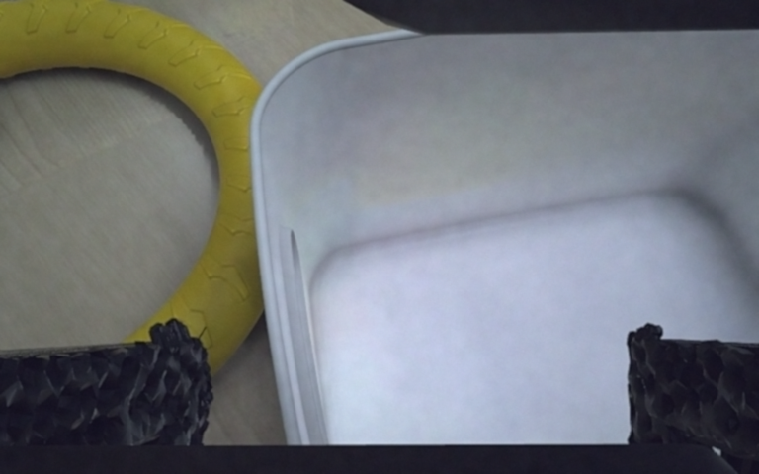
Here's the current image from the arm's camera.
In the hand cam, gripper up or down to aim squarely at the point at (730,51)? -> Up
Tell me which way, left or right, the TCP should go for the point at (467,274). -> Right
Is 12 cm more than the distance from the fingertips to the point at (519,288)? -> No
Must the end effector translate rightward to align with the point at (730,51)? -> Yes
Depth reading at the point at (730,51)? -> About 27.6 cm
Forward gap along the tool axis between gripper tips and the point at (467,274)? -> About 22.6 cm
